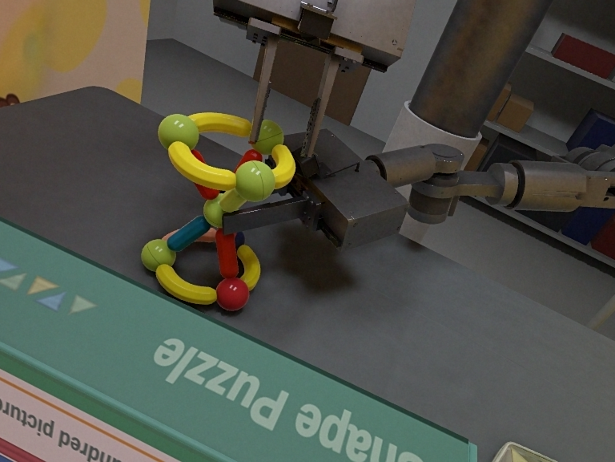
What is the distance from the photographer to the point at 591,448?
45.3 cm

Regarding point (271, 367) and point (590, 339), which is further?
point (590, 339)

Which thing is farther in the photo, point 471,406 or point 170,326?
point 471,406

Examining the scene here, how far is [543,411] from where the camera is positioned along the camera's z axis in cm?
47.6

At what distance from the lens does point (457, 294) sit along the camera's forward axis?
1.981 feet

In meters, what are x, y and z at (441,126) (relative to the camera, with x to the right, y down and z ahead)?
(0.236, -0.183, 0.752)

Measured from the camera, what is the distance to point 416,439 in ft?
0.58

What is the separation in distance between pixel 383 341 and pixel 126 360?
361mm

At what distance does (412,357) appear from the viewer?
48.0cm

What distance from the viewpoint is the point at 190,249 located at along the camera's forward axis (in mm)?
509

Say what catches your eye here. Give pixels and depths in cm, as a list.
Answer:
- straight stick (229, 270): 43.6 cm
- yellow curved stick (283, 168): 38.4 cm
- green ball (162, 255): 44.6 cm

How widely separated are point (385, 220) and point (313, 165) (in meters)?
0.10

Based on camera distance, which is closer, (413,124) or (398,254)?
(398,254)

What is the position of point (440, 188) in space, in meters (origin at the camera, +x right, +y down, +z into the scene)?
(0.180, -0.057, 0.578)

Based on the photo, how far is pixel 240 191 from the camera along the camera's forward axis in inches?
13.94

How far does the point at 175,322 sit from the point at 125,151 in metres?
0.51

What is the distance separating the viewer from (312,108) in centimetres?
39.2

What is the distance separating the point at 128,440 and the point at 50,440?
38 mm
